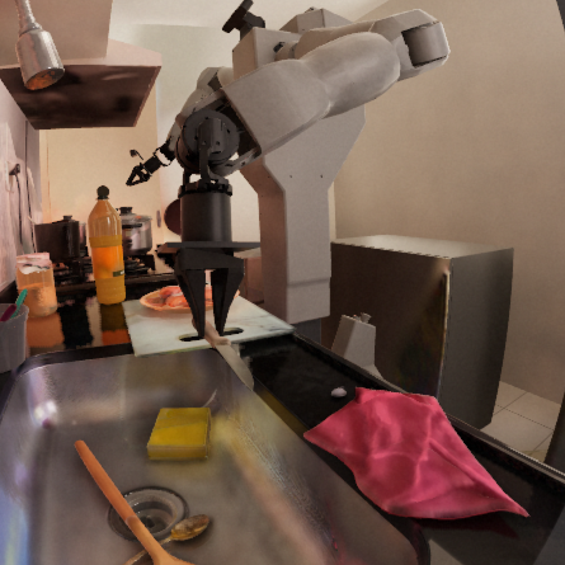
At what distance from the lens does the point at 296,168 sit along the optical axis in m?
1.065

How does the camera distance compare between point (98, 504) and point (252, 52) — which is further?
point (252, 52)

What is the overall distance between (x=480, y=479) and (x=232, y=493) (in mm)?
283

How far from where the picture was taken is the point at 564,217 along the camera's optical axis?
1.610m

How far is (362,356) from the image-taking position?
1360 mm

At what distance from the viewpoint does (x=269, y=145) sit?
1.373 ft

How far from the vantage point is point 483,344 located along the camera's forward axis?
4.883 feet

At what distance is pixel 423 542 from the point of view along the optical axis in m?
0.201

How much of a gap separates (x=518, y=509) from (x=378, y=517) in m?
0.104

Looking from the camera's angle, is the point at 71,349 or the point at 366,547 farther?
the point at 71,349

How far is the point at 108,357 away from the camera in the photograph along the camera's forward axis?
0.566 m

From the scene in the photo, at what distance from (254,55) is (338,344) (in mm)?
989

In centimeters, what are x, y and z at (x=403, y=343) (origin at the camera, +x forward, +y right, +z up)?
(156.4, 50.9, -25.6)

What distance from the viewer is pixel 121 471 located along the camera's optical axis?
430 mm

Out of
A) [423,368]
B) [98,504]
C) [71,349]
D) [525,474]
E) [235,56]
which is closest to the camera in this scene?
[525,474]

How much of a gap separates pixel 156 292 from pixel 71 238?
402mm

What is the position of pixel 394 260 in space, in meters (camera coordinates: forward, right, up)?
(1.558, 0.464, 0.085)

